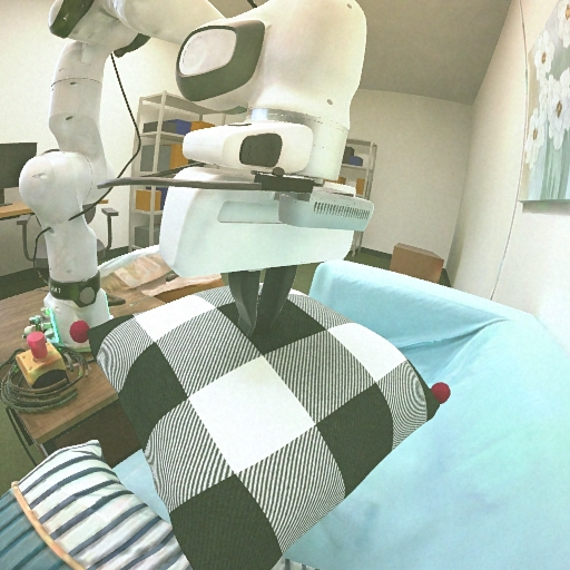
Q: Checking: how far is the point at (125, 389) from my camera right now, in cm?
A: 27.0 cm.
Q: How much distance separates the camera from the point at (322, 109), in cm?
A: 18.3 cm.
Q: Depth to the point at (238, 43), please. Report lengths in cm.
A: 17.1 cm.
Q: I want to know how far the point at (273, 20) is from the camera. Report lengths in cm.
A: 16.5 cm.
